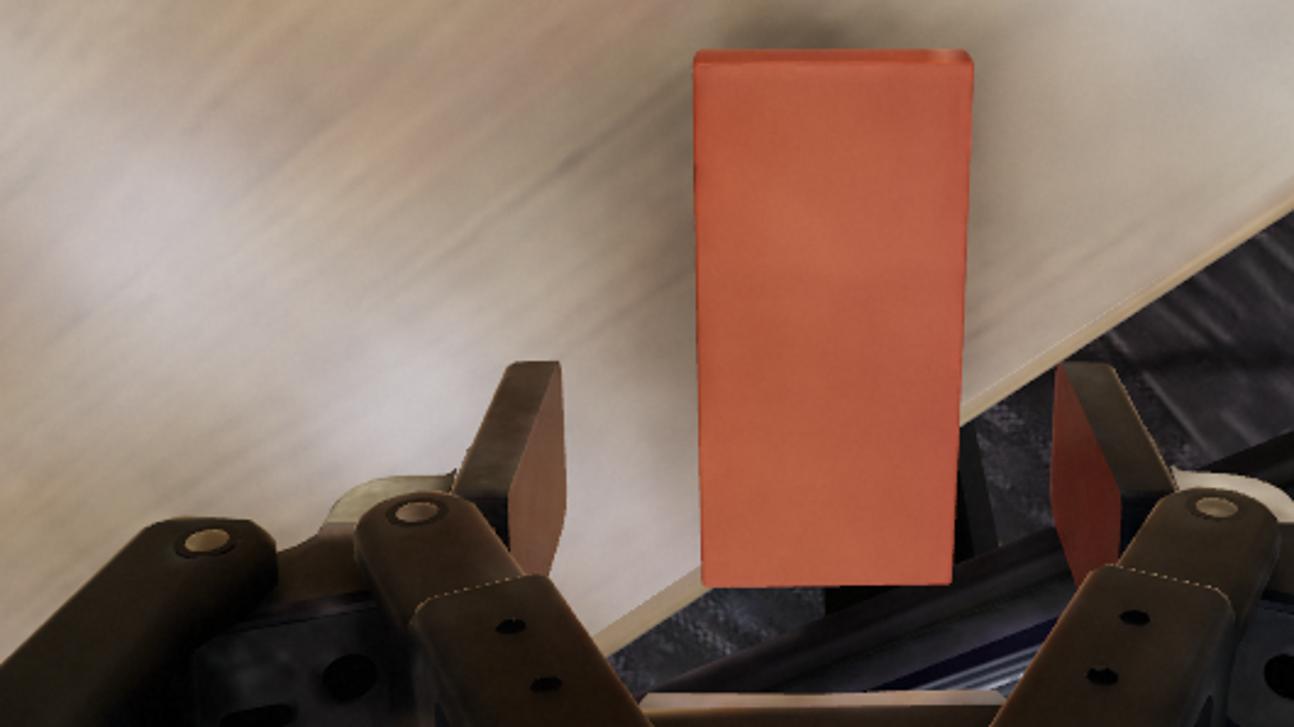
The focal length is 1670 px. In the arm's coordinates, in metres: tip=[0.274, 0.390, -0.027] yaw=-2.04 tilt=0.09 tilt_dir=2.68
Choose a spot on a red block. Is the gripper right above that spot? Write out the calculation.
Red block: at (787, 259)
Going straight down, the gripper lands at: (811, 350)
Offset right in the picture ≈ -0.003 m
Offset up in the picture ≈ 0.014 m
Picture right, in the arm's axes = (cos(yaw), sin(yaw)) = (cos(-2.04), sin(-2.04)) = (-0.452, -0.892)
Picture up, in the arm's axes = (-sin(yaw), cos(yaw)) = (0.892, -0.452)
Move = offset right · picture right + offset up · picture up = -0.003 · (-0.452, -0.892) + 0.014 · (0.892, -0.452) = (0.014, -0.004) m
Target = tip + move = (0.274, 0.390) + (0.014, -0.004) = (0.288, 0.386) m
Distance to move = √(0.014² + (-0.004)²) = 0.015 m
Lined up (within 0.02 m)? 0.015 < 0.02, so yes
